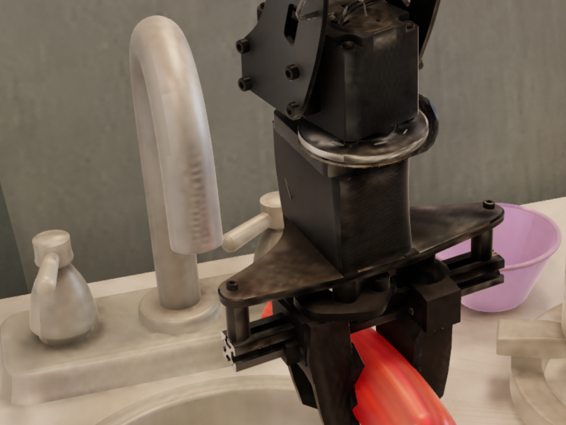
<question>which is deeper the tap handle at (64, 303) or the spout at (173, 212)</question>
<answer>tap handle</answer>
<question>Any idea how far pixel (267, 416) is from the tap handle at (64, 303), in metres? No need to be exact.</question>
<answer>0.10</answer>
<question>From the camera, how far is pixel (389, 152), in metres? No need to be exact.</question>
<answer>0.40</answer>
<question>What's the z-distance of pixel (267, 416) from the camera, in metres? No need to be exact.</question>
<answer>0.59</answer>
<question>Pixel (216, 29) or pixel (286, 255): which one is farther away from the camera?</question>
<answer>pixel (216, 29)</answer>
<question>Find out if pixel (418, 279) is farther than 0.8 m from the camera
Yes or no?</question>
<answer>No</answer>
